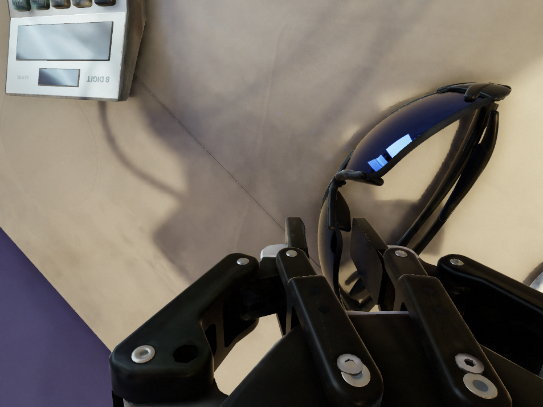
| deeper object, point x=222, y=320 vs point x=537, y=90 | point x=537, y=90 |
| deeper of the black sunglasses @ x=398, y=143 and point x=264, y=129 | point x=264, y=129 |
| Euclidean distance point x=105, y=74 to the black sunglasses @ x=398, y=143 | 0.169 m |
